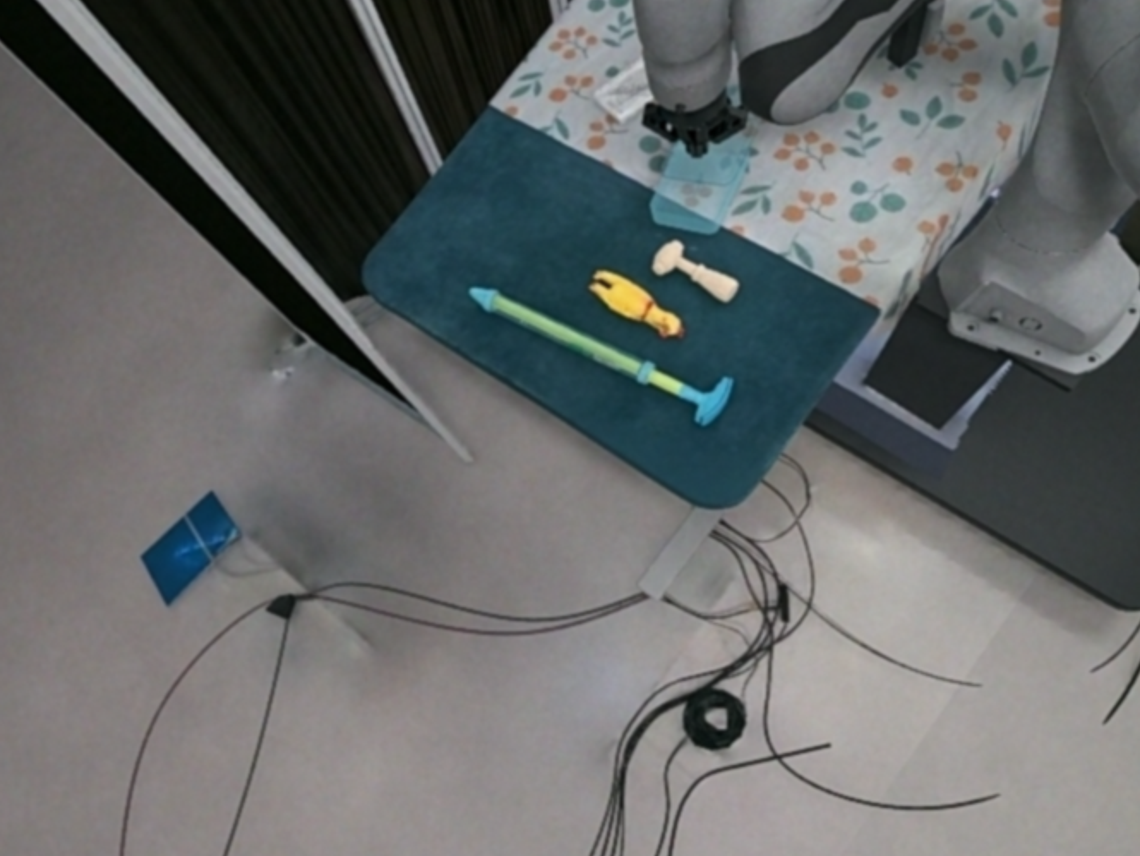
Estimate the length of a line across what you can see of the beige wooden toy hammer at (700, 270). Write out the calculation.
Real size ≈ 12.0 cm
Edges: (658, 253), (737, 286)
Size in pixels = √((737 − 658)² + (286 − 253)²) = 86 px
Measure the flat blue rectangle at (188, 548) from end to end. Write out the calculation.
Real size ≈ 26.5 cm
Edges: (154, 583), (226, 511)
Size in pixels = √((226 − 154)² + (583 − 511)²) = 102 px
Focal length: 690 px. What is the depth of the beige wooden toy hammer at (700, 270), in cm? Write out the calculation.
Distance from the camera = focal length × real size ÷ size in pixels = 690 × 12.0 ÷ 86 = 96.3 cm
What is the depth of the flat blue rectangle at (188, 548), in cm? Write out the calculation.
Distance from the camera = focal length × real size ÷ size in pixels = 690 × 26.5 ÷ 102 = 179.3 cm
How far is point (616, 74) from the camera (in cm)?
113.1
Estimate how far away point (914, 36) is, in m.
0.88
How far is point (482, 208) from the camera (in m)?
1.12
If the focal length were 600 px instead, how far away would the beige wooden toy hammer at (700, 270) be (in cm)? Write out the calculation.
Distance from the camera = focal length × real size ÷ size in pixels = 600 × 12.0 ÷ 86 = 83.7 cm
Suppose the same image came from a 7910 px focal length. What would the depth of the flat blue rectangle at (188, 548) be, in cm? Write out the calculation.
Distance from the camera = focal length × real size ÷ size in pixels = 7910 × 26.5 ÷ 102 = 2055.0 cm
